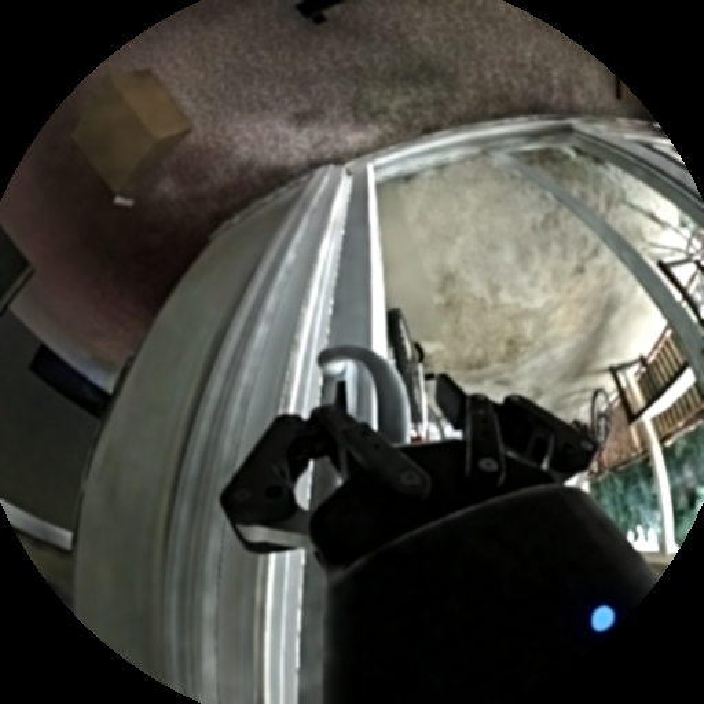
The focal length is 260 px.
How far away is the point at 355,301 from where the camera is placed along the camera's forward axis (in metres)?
0.305

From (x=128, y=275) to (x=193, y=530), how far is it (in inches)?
70.39

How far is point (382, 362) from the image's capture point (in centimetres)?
17.9

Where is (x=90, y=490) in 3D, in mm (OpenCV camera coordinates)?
(-625, 330, 339)

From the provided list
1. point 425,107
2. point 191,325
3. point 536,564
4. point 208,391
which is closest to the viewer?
point 536,564

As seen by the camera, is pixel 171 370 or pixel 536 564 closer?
pixel 536 564

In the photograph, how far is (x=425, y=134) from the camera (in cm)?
69.7

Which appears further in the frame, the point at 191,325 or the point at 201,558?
the point at 191,325

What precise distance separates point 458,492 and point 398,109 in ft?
3.468

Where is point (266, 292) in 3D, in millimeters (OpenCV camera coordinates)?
(-121, -85, 353)

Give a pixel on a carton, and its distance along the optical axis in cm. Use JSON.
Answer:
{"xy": [165, 121], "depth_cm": 50.2}

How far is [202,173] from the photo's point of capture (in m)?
0.810

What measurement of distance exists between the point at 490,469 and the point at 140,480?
0.421 meters

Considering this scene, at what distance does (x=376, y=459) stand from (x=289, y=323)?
0.838 ft

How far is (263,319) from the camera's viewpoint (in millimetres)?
316

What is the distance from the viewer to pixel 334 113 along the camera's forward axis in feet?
2.151

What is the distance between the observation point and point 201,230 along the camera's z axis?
103.6cm

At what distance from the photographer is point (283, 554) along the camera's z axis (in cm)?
19.4
